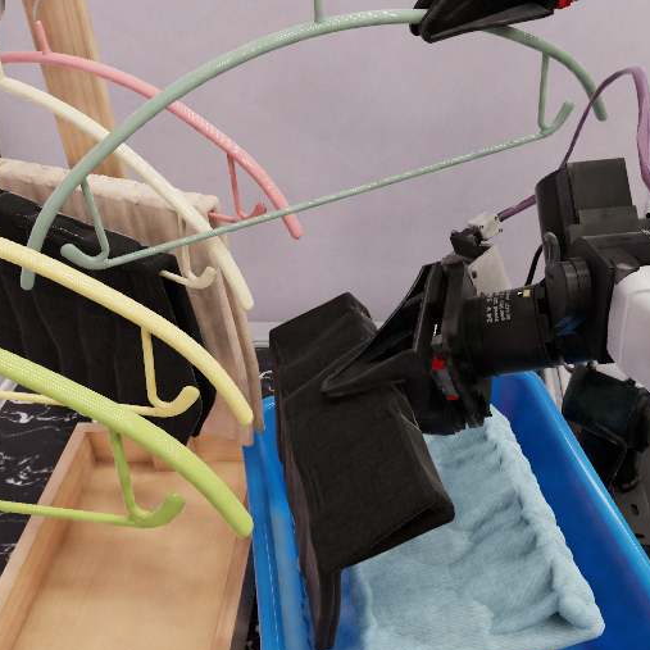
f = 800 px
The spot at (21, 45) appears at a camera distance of 103 centimeters.
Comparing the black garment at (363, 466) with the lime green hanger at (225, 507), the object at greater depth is the black garment.
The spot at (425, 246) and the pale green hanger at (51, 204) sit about 71 centimeters from each other.
